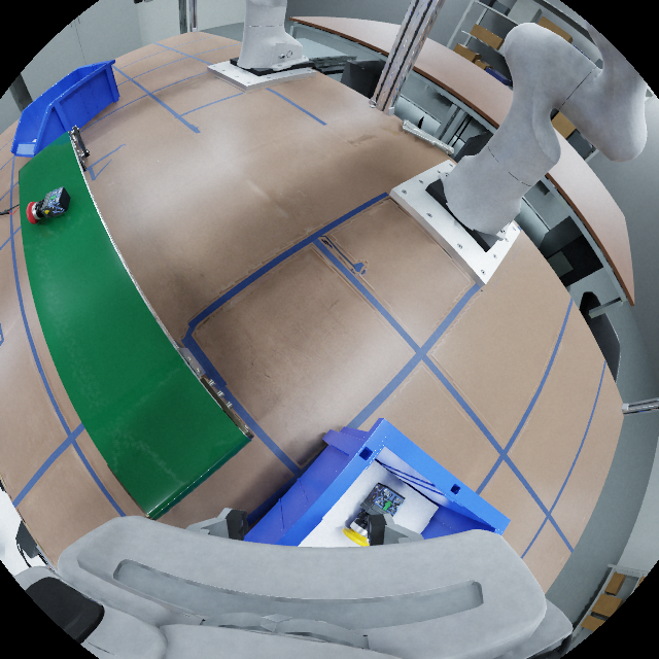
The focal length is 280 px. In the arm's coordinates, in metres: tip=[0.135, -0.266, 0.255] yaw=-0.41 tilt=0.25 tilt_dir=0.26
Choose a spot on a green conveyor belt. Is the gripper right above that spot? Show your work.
Green conveyor belt: pixel (131, 417)
Where the gripper would land: (289, 469)
Error right in the picture ≈ -0.177 m
Error up in the picture ≈ 0.054 m
Picture right, in the arm's axes = (cos(yaw), sin(yaw)) = (cos(-0.41), sin(-0.41)) = (0.917, -0.399)
Picture up, in the arm's axes = (-sin(yaw), cos(yaw)) = (0.399, 0.917)
Move = error right · picture right + error up · picture up = -0.177 · (0.917, -0.399) + 0.054 · (0.399, 0.917) = (-0.141, 0.120) m
New position = tip + move = (0.135, -0.266) + (-0.141, 0.120) = (-0.006, -0.146) m
Distance to move = √((-0.141)² + 0.120²) = 0.185 m
Lined up (within 0.02 m)? 0.185 ≥ 0.02, so no
